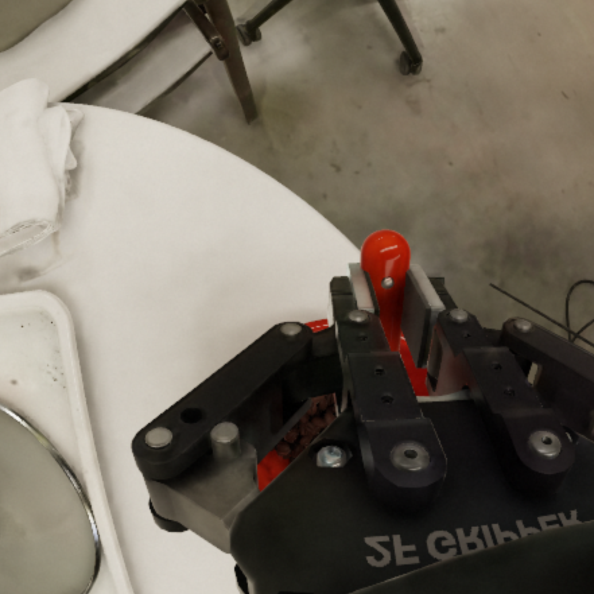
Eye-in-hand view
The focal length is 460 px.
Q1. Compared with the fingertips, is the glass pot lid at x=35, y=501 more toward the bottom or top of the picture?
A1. The glass pot lid at x=35, y=501 is closer to the bottom edge than the fingertips.

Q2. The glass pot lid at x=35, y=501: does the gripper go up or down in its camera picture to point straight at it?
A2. Down.

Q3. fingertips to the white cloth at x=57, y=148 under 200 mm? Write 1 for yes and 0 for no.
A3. 0

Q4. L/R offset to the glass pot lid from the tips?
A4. 242 mm left to line up with the glass pot lid.

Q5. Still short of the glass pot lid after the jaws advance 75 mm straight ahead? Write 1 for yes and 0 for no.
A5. 0

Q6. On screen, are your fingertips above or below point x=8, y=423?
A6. In the photo, the fingertips are above point x=8, y=423.

